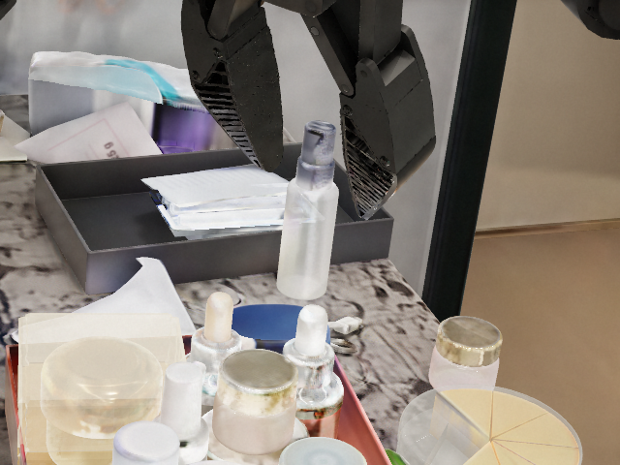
Estimate how far the translucent spray bottle at pixel <299, 274> lies from the point at <135, 171> in the physical scene. Tell me briefly. My estimate is 155 millimetres.
What's the distance from my viewpoint to the translucent spray bottle at pixel <299, 274>? Tell me briefly. Roughly 800 millimetres from the viewpoint.
depth check: the point at <431, 242> beyond the point at <84, 298>? Yes or no? yes
What distance separates the point at <135, 171> from the camera? Tell me briefly. I'd estimate 895 millimetres.
Work out which of the point at <502, 32> and the point at <19, 216> is closer to the camera. Tell me briefly. That would be the point at <19, 216>.
